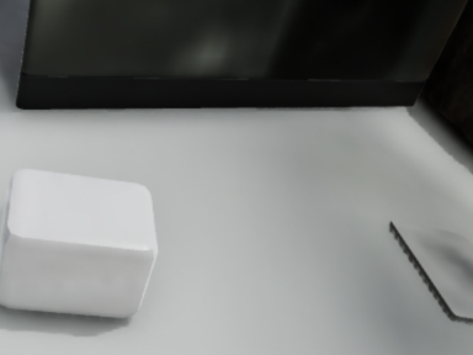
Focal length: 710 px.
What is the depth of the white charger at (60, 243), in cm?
17.6
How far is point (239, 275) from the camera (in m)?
0.225
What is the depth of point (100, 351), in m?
0.187
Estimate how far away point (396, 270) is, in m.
0.247
